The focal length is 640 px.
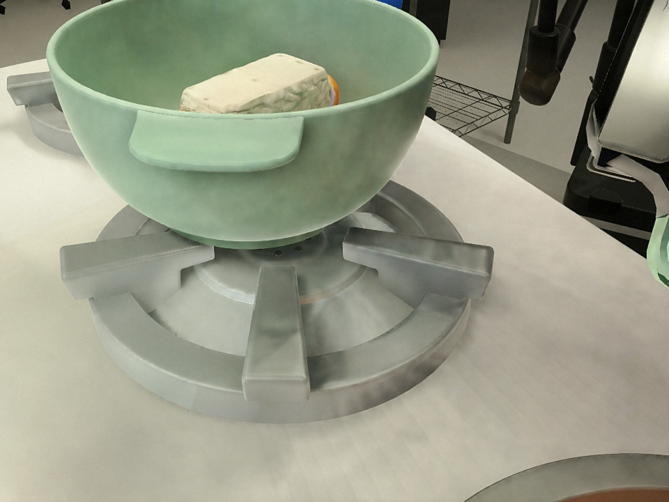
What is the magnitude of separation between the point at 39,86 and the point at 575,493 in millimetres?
294

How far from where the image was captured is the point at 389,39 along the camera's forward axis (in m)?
0.228

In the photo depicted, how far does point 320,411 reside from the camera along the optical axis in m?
0.177

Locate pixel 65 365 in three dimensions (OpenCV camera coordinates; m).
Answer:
(-0.083, 0.035, 0.193)

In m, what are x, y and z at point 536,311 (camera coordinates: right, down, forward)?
(0.068, 0.020, 0.218)

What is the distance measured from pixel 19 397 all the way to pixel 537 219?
20.0cm

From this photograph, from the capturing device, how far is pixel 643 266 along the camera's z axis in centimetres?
23.9

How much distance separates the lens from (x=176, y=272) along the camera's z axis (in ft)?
0.669

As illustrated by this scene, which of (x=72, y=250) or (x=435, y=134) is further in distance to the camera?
(x=435, y=134)

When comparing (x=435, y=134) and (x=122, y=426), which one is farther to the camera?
(x=435, y=134)

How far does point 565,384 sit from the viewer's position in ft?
0.632

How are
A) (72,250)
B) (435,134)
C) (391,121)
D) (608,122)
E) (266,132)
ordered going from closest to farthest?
(608,122) < (266,132) < (391,121) < (72,250) < (435,134)

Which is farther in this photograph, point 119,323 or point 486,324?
point 486,324

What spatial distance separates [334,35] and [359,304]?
108mm

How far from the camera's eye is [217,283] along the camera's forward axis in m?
0.203

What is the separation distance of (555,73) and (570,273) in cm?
31.9

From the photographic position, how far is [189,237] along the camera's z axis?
20.3cm

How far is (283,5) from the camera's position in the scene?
0.807ft

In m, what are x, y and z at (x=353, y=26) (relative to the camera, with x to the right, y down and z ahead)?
(0.007, -0.084, 0.239)

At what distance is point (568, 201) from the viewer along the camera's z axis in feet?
1.853

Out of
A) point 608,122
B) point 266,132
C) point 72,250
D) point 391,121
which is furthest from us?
point 72,250

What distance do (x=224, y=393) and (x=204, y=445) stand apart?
15mm

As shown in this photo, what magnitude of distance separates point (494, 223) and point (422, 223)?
3.8 cm
